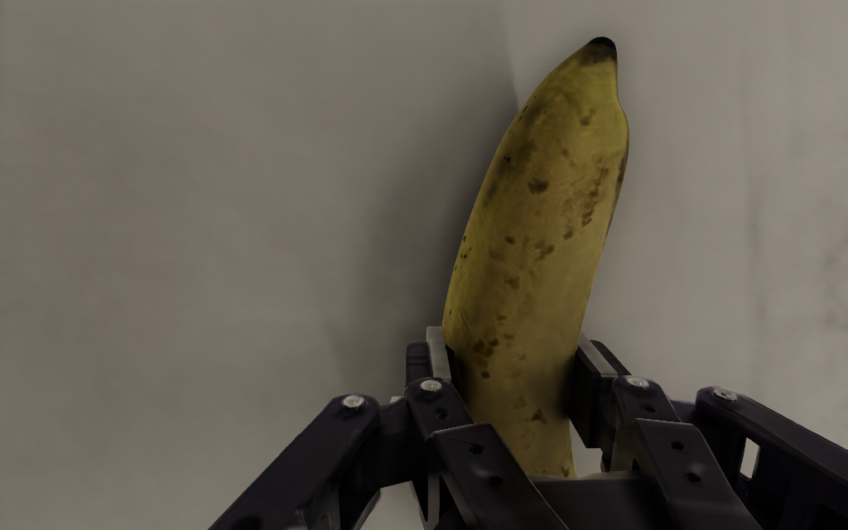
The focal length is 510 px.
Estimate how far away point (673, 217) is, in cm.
17.9
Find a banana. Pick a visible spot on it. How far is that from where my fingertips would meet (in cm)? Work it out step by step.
Where the fingertips would meet: pixel (498, 350), depth ≈ 17.0 cm
Banana: pixel (560, 140), depth ≈ 12.5 cm
Forward = object depth − fingertip depth = 12.5 − 17.0 = -4.5 cm
Right of the fingertips ≈ 0.8 cm
Down from the fingertips ≈ -5.9 cm
Straight-line distance = √(forward² + right² + down²) = √((-4.5)² + 0.8² + (-5.9)²) = 7.5 cm
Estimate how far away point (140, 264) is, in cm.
17.4
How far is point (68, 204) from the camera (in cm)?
16.7
